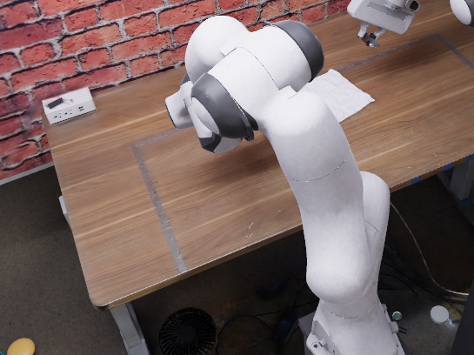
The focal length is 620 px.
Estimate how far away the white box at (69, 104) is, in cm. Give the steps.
True size ≈ 13.8 cm
Endpoints: (45, 112), (92, 97)
Size in the image = √((92 - 45)² + (112 - 97)²) = 49 px
Depth = focal length × true size / size in the image = 620 × 13.8 / 49 = 174.6 cm
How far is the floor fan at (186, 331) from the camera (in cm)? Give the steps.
True size ≈ 20.4 cm
Endpoints: (160, 331), (217, 331)
Size in the image = 217 - 160 = 57 px
Depth = focal length × true size / size in the image = 620 × 20.4 / 57 = 221.9 cm
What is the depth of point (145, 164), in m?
1.70
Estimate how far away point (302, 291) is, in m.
2.38
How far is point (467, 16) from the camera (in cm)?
112.7
